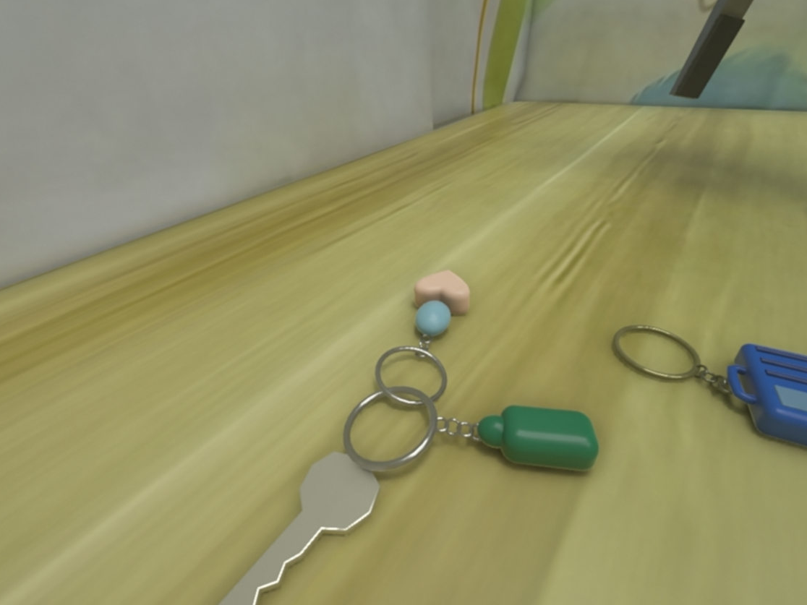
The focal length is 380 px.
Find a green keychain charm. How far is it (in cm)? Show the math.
Pixel: (552, 433)
Opposite edges: (444, 424), (598, 443)
Size in the image = √((598 − 444)² + (443 − 424)²) = 155 px
Actual size ≈ 3.7 cm
Depth = focal length × actual size ÷ size in the image = 380 × 3.7 ÷ 155 = 9.1 cm
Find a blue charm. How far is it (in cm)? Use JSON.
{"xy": [790, 385], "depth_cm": 10.2}
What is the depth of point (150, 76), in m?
0.220
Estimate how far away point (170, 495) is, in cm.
9.7
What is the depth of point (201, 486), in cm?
9.9
